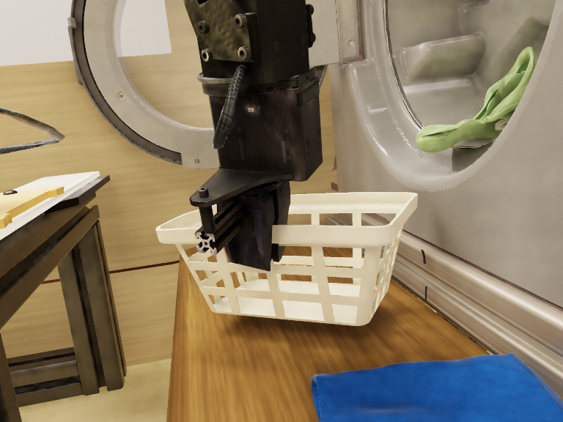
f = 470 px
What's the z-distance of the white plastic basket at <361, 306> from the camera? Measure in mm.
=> 260
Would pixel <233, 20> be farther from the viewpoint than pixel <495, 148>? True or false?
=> False.
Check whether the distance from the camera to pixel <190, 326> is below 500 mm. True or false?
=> True.
